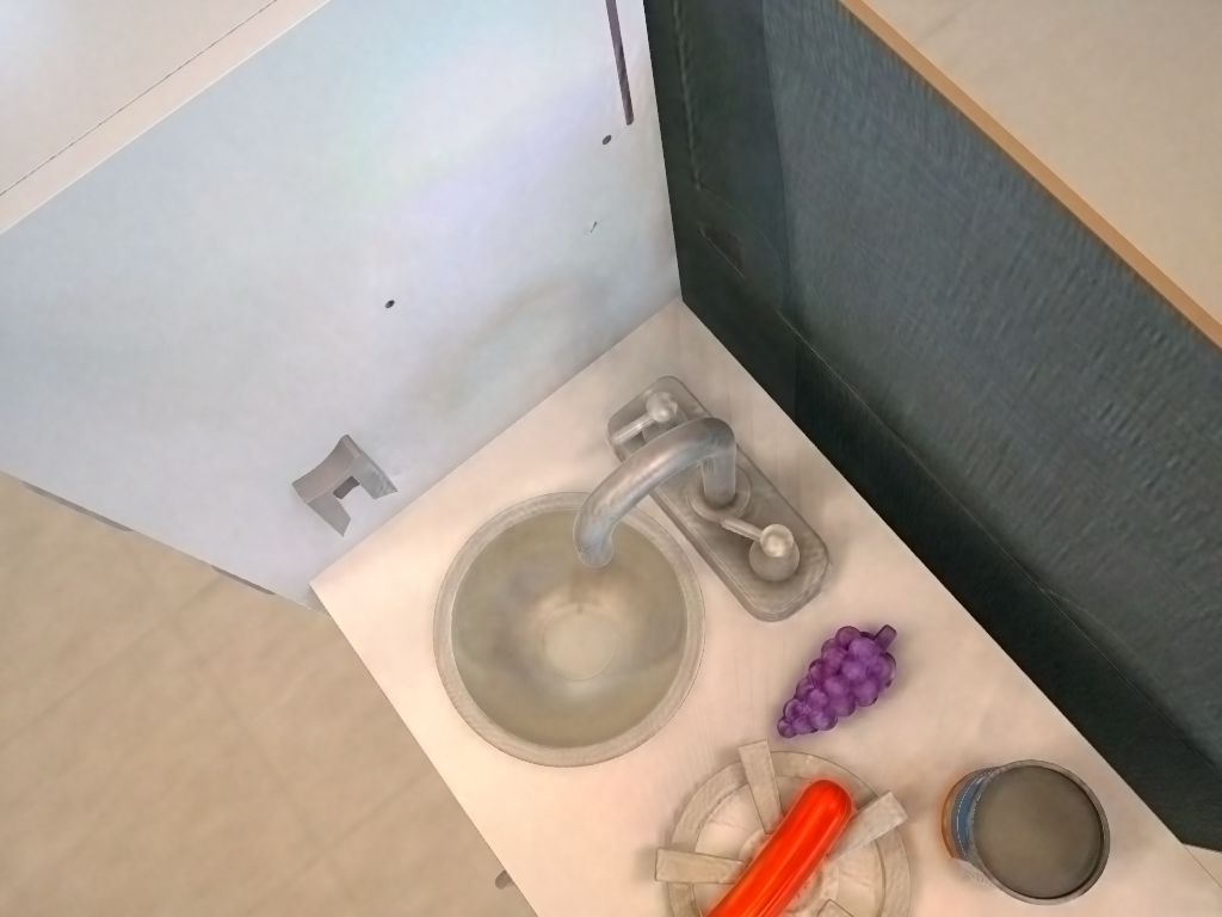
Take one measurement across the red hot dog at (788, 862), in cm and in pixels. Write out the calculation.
Physical size ≈ 2.6 cm
Edges: (766, 845), (808, 878)
Size in pixels = √((808 - 766)² + (878 - 845)²) = 53 px
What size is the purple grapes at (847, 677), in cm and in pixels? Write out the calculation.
Physical size ≈ 7.0 cm
Edges: (811, 732), (882, 626)
Size in pixels = √((882 - 811)² + (732 - 626)²) = 128 px
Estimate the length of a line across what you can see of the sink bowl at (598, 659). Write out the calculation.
Physical size ≈ 16.2 cm
Edges: (569, 491), (569, 767)
Size in pixels = 767 - 491 = 276 px
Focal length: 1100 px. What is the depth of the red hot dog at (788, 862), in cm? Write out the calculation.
Distance from the camera = focal length × physical size / size in pixels = 1100 × 2.6 / 53 = 54.0 cm
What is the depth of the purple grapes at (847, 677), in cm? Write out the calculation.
Distance from the camera = focal length × physical size / size in pixels = 1100 × 7.0 / 128 = 60.2 cm
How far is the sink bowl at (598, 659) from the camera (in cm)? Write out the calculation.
Distance from the camera = focal length × physical size / size in pixels = 1100 × 16.2 / 276 = 64.6 cm
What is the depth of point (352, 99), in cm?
38.2
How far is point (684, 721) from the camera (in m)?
0.630
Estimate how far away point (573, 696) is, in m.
0.692
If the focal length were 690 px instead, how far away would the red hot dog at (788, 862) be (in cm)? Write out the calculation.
Distance from the camera = focal length × physical size / size in pixels = 690 × 2.6 / 53 = 33.8 cm
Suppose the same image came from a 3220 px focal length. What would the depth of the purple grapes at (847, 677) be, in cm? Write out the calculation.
Distance from the camera = focal length × physical size / size in pixels = 3220 × 7.0 / 128 = 176.1 cm
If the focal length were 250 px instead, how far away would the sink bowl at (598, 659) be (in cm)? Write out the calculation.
Distance from the camera = focal length × physical size / size in pixels = 250 × 16.2 / 276 = 14.7 cm
